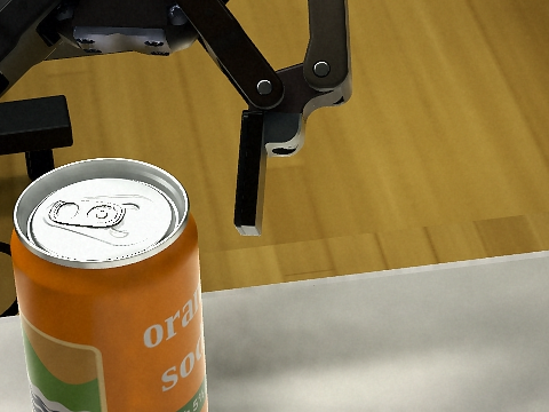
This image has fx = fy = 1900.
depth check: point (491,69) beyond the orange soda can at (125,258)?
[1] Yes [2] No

1

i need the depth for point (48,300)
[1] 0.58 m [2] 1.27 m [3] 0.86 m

1

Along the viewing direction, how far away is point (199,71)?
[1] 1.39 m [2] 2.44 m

2

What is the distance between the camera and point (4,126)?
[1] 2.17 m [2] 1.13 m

1

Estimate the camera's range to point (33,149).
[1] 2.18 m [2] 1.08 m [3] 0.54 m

1

